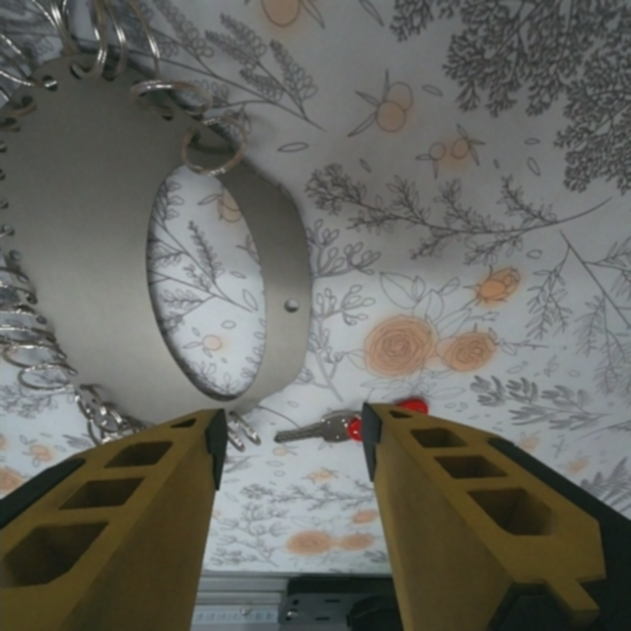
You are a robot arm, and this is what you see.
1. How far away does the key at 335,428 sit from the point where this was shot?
175 mm
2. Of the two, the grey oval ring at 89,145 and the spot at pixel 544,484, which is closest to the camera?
The spot at pixel 544,484
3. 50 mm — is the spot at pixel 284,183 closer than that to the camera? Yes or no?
No
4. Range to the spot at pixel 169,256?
122 mm
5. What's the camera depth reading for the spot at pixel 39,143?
96 mm
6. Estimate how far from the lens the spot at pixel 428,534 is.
53 mm
